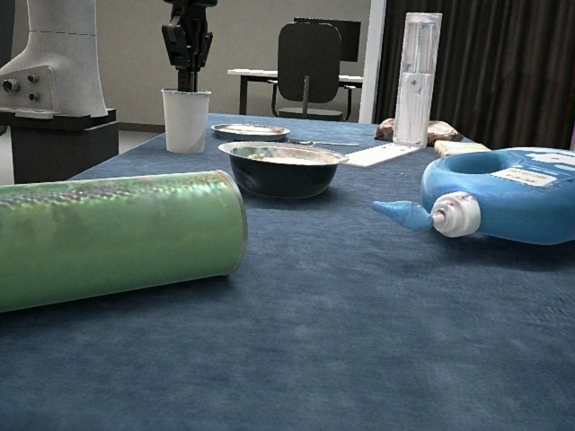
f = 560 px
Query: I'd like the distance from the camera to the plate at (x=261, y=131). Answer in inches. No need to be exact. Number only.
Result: 41
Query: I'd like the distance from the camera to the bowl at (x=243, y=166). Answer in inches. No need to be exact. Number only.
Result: 22
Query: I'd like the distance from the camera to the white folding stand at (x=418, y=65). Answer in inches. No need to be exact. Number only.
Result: 37
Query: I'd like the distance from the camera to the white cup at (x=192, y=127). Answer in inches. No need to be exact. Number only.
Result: 31
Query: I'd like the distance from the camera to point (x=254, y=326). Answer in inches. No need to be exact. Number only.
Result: 12
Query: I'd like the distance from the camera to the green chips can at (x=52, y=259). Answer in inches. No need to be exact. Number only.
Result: 11
